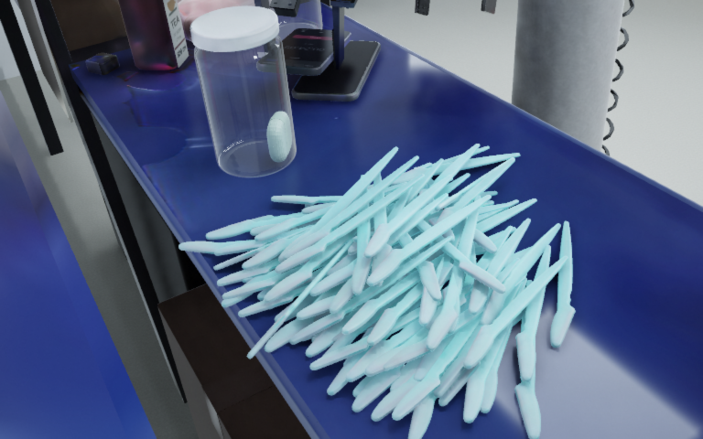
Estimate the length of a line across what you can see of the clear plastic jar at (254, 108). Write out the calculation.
Physical span ≈ 8.1 cm
Edge pixels: (206, 115), (290, 103)
Apparent span = sqrt((290 - 206)^2 + (115 - 103)^2) = 85 px
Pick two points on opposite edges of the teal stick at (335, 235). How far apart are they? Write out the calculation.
Physical span ≈ 13.3 cm
Edge pixels: (277, 273), (410, 188)
Apparent span = sqrt((410 - 277)^2 + (273 - 188)^2) = 158 px
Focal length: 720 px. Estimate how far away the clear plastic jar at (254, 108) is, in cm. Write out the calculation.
Distance from the camera = focal length * physical span / apparent span = 720 * 8.1 / 85 = 68.6 cm
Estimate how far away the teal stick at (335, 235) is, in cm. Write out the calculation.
Distance from the camera = focal length * physical span / apparent span = 720 * 13.3 / 158 = 60.6 cm
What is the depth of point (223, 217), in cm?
66.8
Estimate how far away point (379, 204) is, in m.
0.59
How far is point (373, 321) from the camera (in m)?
0.53
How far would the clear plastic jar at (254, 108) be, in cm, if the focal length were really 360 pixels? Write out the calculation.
Distance from the camera = focal length * physical span / apparent span = 360 * 8.1 / 85 = 34.3 cm
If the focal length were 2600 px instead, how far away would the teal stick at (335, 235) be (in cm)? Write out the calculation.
Distance from the camera = focal length * physical span / apparent span = 2600 * 13.3 / 158 = 218.9 cm
